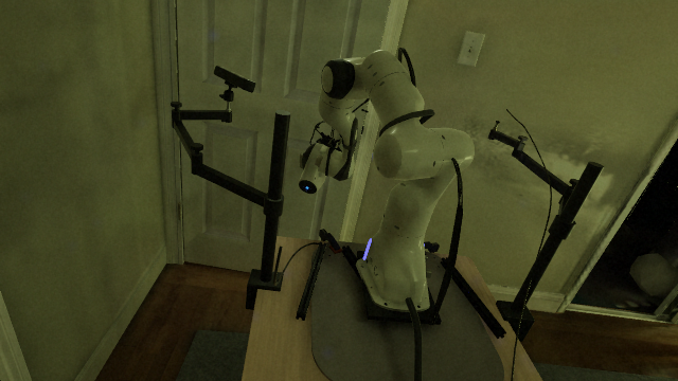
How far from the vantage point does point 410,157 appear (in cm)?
73.9

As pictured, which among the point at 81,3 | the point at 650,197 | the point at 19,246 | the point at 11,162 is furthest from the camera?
the point at 650,197

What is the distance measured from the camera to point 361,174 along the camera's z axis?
5.779 feet

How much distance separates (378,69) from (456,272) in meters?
0.591

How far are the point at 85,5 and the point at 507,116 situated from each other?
5.235 feet

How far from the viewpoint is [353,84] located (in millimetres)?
953

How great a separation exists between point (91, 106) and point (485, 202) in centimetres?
168.9

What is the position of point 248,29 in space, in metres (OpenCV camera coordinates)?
(-0.355, -0.633, 1.452)

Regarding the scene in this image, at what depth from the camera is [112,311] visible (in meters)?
1.480

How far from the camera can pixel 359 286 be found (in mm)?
941

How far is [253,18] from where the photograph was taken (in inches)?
56.41

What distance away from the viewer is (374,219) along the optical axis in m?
1.899

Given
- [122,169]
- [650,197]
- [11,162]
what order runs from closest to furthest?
[11,162] < [122,169] < [650,197]

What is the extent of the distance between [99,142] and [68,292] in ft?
1.594

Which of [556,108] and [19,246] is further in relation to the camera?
[556,108]

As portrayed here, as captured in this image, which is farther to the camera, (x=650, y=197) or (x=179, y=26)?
(x=650, y=197)

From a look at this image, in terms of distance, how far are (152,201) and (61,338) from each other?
675 mm

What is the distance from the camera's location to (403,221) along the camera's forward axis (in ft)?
2.792

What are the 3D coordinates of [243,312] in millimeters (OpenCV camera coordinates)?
(-469, 598, 1811)

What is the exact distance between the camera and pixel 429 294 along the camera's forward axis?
0.911m

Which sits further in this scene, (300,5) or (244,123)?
(244,123)

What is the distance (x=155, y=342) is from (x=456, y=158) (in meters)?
1.495

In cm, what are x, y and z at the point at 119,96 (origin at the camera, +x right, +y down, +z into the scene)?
(-76.6, -32.7, 129.1)
